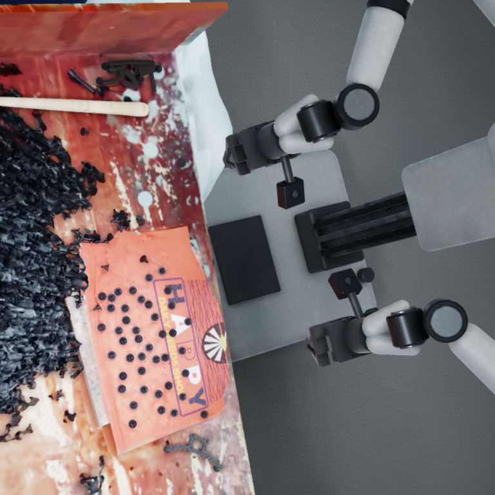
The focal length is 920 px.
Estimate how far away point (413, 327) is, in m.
1.397
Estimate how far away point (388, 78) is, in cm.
280.5
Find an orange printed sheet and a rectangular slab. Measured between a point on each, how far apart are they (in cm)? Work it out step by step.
Orange printed sheet: pixel (156, 250), depth ~ 158.2 cm
Rectangular slab: pixel (92, 378), depth ~ 150.5 cm
Difference in the image plane ~ 23.0 cm
Depth difference = 158.2 - 150.5 = 7.7 cm
Distance = sqrt(difference in the image plane**2 + depth difference**2) = sqrt(23.0**2 + 7.7**2) = 24.3 cm
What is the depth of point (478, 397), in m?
2.782
